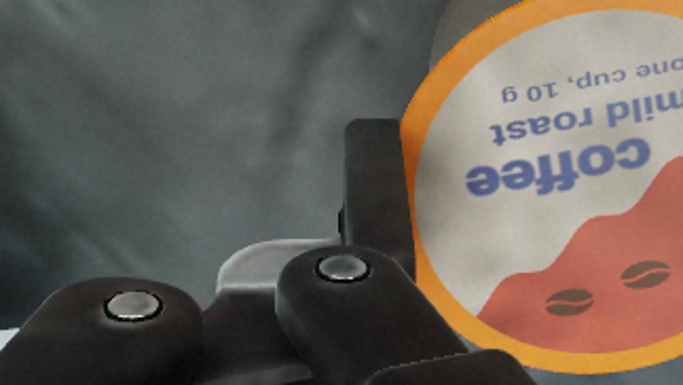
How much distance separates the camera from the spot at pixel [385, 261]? 12.6 cm.
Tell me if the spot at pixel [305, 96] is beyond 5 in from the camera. Yes.
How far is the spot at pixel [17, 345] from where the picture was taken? 11.4 cm.
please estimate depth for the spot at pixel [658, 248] 16.8 cm.
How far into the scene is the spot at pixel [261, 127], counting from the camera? 21.2 cm.
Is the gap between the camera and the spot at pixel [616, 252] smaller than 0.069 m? No.
